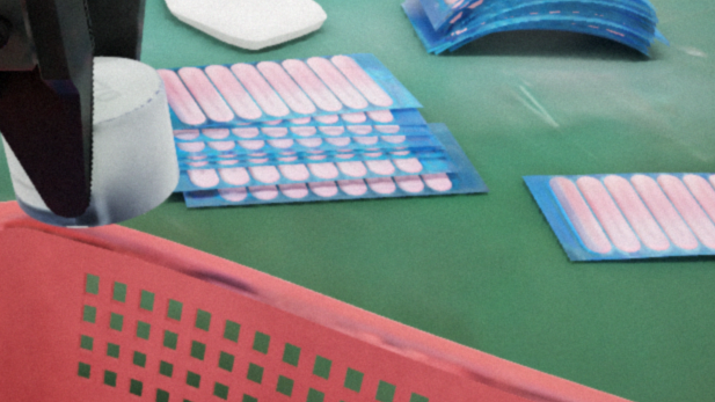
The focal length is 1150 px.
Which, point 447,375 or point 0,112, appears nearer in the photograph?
point 0,112

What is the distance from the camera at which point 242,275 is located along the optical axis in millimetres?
296

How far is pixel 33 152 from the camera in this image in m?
0.20

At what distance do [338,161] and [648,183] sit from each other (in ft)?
0.42

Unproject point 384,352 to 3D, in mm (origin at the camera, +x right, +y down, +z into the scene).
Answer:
(6, 37, 281)

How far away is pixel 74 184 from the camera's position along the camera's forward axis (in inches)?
8.26

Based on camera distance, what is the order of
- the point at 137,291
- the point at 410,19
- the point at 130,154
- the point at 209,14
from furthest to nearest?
the point at 410,19 → the point at 209,14 → the point at 137,291 → the point at 130,154

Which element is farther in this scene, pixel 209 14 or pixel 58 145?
pixel 209 14

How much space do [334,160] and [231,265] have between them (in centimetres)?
16.4

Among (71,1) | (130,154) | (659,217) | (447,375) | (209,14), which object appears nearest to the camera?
(71,1)

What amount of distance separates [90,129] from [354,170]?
25.1cm

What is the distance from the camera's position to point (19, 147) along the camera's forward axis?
0.20m

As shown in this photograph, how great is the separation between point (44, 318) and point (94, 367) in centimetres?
1.9

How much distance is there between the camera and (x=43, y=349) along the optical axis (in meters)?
0.32

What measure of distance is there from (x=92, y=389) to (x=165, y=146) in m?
0.12

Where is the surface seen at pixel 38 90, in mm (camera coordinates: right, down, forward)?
(-54, -19, 196)

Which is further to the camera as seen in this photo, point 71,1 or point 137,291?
point 137,291

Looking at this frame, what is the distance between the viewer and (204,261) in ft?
0.98

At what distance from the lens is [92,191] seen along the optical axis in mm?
213

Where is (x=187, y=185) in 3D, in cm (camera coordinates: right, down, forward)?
(-6.3, -0.6, 43.0)

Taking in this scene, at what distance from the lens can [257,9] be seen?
549mm

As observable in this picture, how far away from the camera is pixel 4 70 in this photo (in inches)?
7.41

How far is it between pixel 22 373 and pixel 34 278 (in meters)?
0.03
